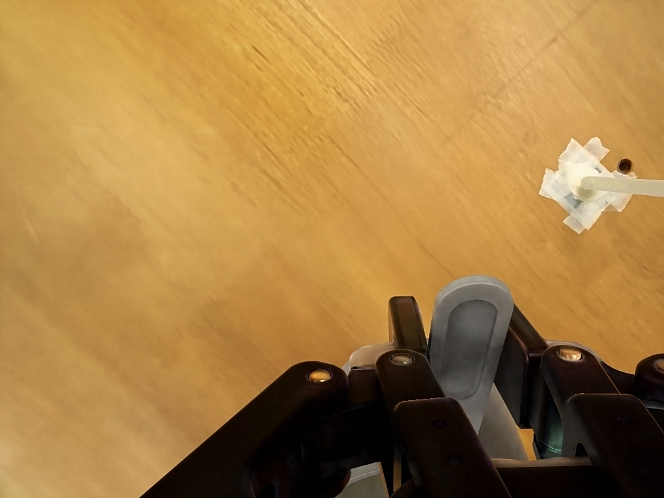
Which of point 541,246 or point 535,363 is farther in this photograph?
point 541,246

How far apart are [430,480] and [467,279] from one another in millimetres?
58

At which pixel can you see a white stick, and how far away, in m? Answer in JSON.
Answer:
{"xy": [594, 182], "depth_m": 0.306}

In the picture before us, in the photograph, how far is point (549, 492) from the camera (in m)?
0.09

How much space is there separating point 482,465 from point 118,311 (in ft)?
0.98

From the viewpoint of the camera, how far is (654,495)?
0.08 metres

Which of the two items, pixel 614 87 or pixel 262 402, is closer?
pixel 262 402

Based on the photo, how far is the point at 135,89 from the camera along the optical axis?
320 millimetres

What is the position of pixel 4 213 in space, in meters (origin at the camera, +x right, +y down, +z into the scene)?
(-0.195, -0.021, 0.335)

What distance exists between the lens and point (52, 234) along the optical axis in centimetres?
33.6

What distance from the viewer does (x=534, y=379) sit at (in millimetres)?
133

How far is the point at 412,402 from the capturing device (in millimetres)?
101

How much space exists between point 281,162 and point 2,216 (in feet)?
0.56

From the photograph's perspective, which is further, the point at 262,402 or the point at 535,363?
the point at 535,363

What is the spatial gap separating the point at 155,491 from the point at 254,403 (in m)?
0.03

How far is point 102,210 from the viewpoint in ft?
1.09

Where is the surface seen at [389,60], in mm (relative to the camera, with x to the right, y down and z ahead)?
(32, -105, 313)

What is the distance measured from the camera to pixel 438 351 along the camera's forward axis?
14.6 cm
